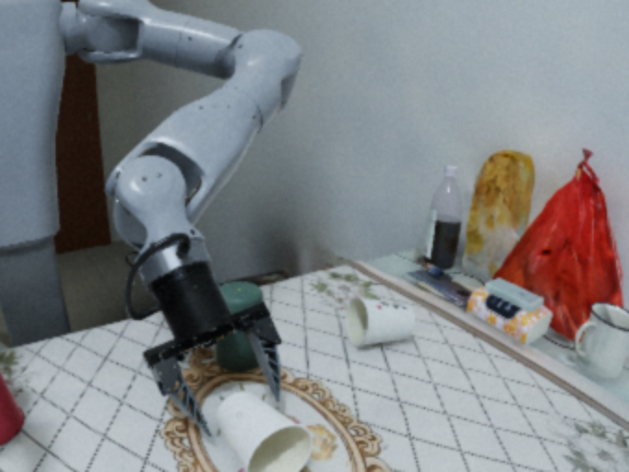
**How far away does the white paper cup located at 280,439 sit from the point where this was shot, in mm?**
397 millimetres

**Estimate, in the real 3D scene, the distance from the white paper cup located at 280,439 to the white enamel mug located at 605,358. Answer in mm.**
521 millimetres

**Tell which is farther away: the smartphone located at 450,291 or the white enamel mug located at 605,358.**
the smartphone

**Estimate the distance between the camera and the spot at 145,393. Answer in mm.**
463 millimetres

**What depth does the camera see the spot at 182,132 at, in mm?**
455 millimetres

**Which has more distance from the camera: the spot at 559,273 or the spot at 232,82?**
the spot at 559,273

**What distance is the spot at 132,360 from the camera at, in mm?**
527 millimetres

